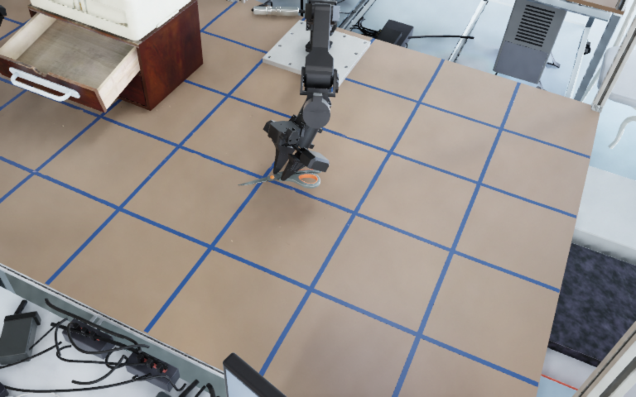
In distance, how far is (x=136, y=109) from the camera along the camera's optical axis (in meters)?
1.614

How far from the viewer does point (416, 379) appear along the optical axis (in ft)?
3.713

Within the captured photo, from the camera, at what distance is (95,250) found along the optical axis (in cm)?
129.0

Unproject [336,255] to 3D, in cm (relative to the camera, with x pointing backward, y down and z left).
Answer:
(-131.9, 12.6, -4.1)

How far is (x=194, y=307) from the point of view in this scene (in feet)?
3.964

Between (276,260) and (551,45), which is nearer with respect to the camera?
(276,260)

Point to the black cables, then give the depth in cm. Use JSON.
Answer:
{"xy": [117, 343], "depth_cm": 117.7}

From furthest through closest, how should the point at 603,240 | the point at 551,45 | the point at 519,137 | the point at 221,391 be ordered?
1. the point at 551,45
2. the point at 603,240
3. the point at 221,391
4. the point at 519,137

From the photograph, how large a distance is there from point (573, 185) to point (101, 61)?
123.7cm

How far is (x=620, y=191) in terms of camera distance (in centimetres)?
212.1

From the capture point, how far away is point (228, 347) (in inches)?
45.36

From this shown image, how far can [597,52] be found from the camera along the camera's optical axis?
2270mm

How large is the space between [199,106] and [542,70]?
1732 millimetres

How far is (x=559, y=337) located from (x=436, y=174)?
0.639m

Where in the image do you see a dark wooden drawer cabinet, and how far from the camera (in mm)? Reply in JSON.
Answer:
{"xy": [176, 58], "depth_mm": 1635}

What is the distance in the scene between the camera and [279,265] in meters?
1.292

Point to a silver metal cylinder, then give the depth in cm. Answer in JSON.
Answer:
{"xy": [285, 11], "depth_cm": 196.4}

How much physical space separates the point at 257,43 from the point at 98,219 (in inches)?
31.47

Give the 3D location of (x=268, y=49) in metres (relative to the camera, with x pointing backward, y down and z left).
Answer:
(-1.847, -0.458, 0.151)

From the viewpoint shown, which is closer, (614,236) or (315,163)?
(315,163)
